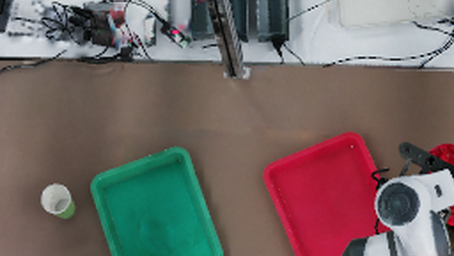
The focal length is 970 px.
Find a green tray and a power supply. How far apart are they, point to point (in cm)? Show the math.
Green tray: pixel (156, 255), depth ≈ 240.2 cm
Power supply: pixel (277, 22), depth ≈ 246.9 cm
Difference across the image ≈ 66.5 cm
Depth difference = 246.9 − 240.2 = 6.7 cm
Distance = √(difference across the image² + depth difference²) = √(66.5² + 6.7²) = 66.8 cm
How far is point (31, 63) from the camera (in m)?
2.554
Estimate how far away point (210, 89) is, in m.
2.491
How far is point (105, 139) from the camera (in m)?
2.486
